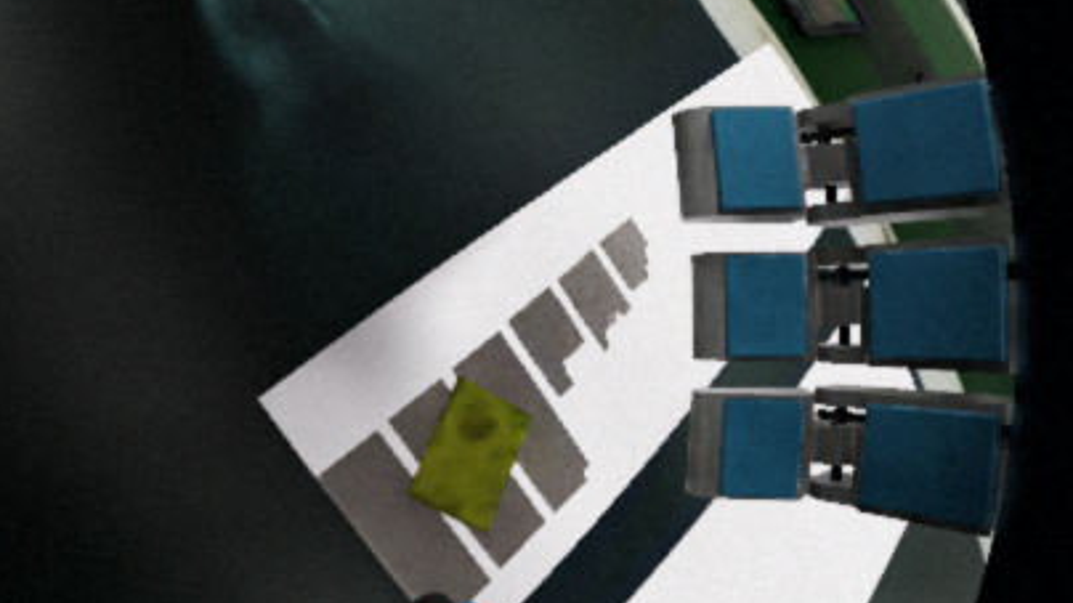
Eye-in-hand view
length (the small olive-green rectangle) (cm) ... 3.7
the small olive-green rectangle camera distance (cm) ... 18.4
